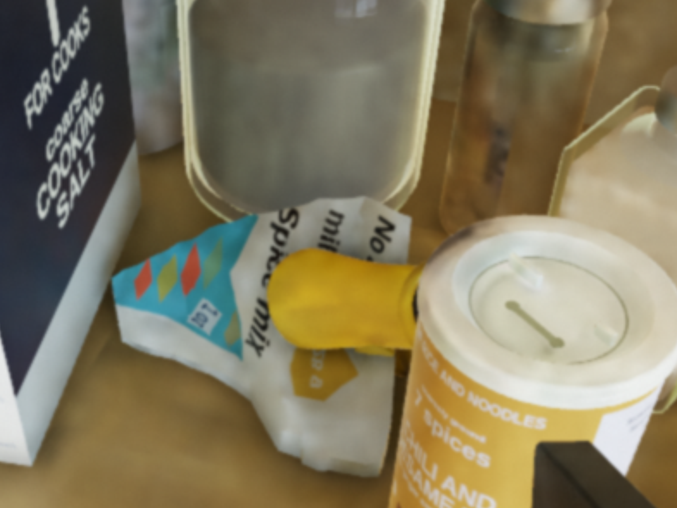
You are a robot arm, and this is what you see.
Tell me how far into the scene the packet at (348, 309) sits, measured from the camera. I need it in mm. Answer in a sentence. The image puts the packet at (348, 309) at a depth of 302 mm.
Would pixel (591, 462) be more than 58 mm from the camera in this shot? Reply YES or NO. YES.
Which of these two is further from the camera: pixel (293, 446), pixel (173, 104)? Answer in a sentence. Of pixel (293, 446) and pixel (173, 104), the one sitting further away is pixel (173, 104).
What distance separates pixel (617, 367) from the camera, in mm? Answer in a sentence. As far as I can tell, pixel (617, 367) is 180 mm from the camera.
